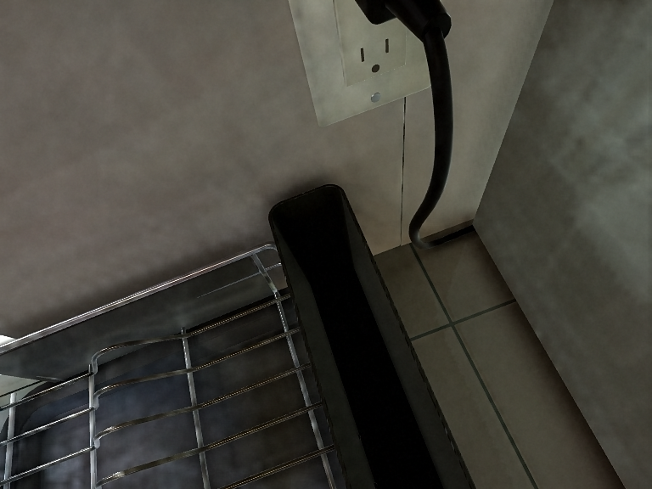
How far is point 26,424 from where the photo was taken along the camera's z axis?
1.072 ft

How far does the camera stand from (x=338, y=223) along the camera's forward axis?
27.7 centimetres

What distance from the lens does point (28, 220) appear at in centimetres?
20.2

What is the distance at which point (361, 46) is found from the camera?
17.5cm

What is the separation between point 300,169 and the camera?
0.237 metres

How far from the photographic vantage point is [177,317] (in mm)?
311

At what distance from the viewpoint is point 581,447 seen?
11.16 inches

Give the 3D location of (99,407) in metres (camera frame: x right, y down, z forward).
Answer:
(-0.205, 0.147, 0.338)

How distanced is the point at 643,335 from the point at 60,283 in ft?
1.151

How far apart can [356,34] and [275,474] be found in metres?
0.306

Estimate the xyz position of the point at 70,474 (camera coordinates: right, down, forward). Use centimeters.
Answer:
(-21.7, 19.4, 31.6)

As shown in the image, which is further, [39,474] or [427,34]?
[39,474]

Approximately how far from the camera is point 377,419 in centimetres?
27.2

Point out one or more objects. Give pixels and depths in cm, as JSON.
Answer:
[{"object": "dish rack cutlery holder", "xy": [311, 264], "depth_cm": 31.6}, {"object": "grey metal dish rack", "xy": [245, 286], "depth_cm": 30.5}]

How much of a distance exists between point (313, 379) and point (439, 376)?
10.8cm

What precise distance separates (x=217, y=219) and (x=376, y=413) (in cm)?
18.0

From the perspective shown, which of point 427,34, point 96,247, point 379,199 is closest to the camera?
point 427,34

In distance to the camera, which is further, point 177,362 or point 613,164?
point 177,362
